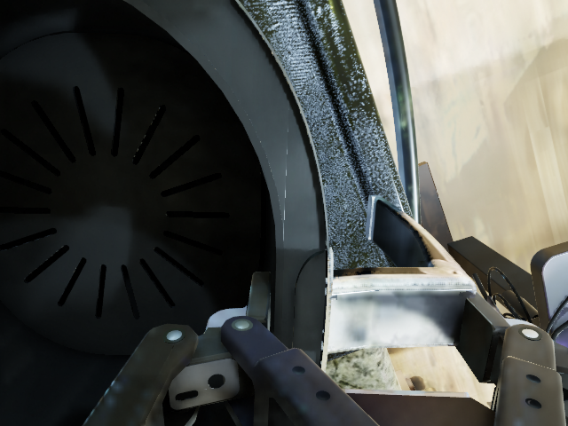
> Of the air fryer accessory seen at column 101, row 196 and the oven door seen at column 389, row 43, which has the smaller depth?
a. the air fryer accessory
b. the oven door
a. the air fryer accessory
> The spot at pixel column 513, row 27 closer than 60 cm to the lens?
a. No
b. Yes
a. No
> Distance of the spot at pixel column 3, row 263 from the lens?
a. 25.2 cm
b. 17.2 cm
a. 25.2 cm
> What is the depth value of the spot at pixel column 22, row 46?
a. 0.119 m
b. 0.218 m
b. 0.218 m
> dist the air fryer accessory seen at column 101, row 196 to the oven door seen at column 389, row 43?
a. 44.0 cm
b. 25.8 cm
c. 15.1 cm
b. 25.8 cm
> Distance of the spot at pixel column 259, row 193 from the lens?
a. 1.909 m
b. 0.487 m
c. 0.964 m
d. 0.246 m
d. 0.246 m
